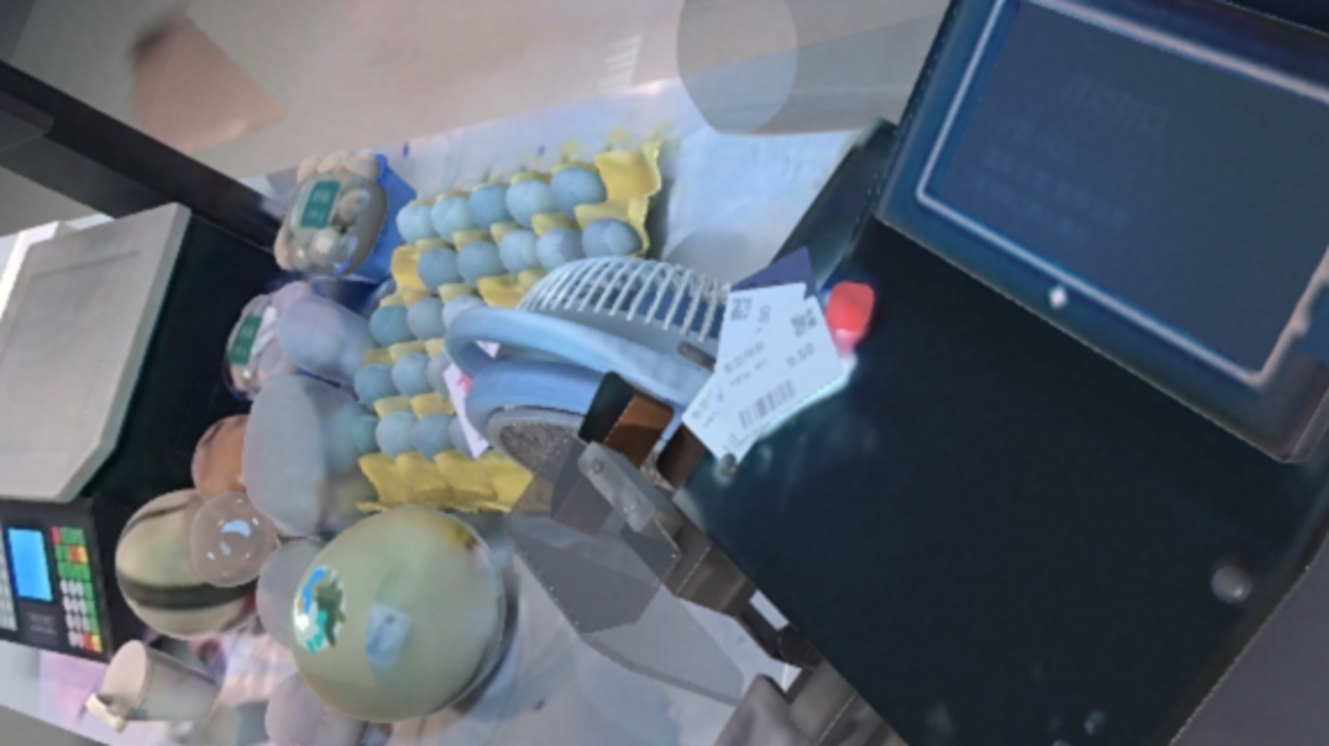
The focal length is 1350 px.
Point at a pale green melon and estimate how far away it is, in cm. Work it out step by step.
Position in the image: (353, 625)
Opposite edges: (318, 697), (479, 536)
Size in pixels = sqrt((479 - 318)^2 + (697 - 536)^2) = 228 px
Real size ≈ 15.5 cm
Distance from the camera = focal length * real size / size in pixels = 1350 * 15.5 / 228 = 91.8 cm
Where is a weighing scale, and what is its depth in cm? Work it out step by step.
Position in the image: (81, 330)
Opposite edges: (12, 499), (119, 218)
Size in pixels = sqrt((119 - 12)^2 + (499 - 218)^2) = 301 px
Real size ≈ 29.7 cm
Distance from the camera = focal length * real size / size in pixels = 1350 * 29.7 / 301 = 133.2 cm
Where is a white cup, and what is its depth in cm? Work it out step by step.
Position in the image: (176, 684)
Opposite edges: (106, 674), (198, 720)
Size in pixels = sqrt((198 - 106)^2 + (720 - 674)^2) = 103 px
Real size ≈ 9.2 cm
Distance from the camera = focal length * real size / size in pixels = 1350 * 9.2 / 103 = 120.6 cm
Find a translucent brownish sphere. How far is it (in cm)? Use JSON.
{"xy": [217, 549], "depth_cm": 108.0}
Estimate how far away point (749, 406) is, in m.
0.40
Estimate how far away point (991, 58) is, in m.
0.36
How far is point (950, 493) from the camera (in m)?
0.35
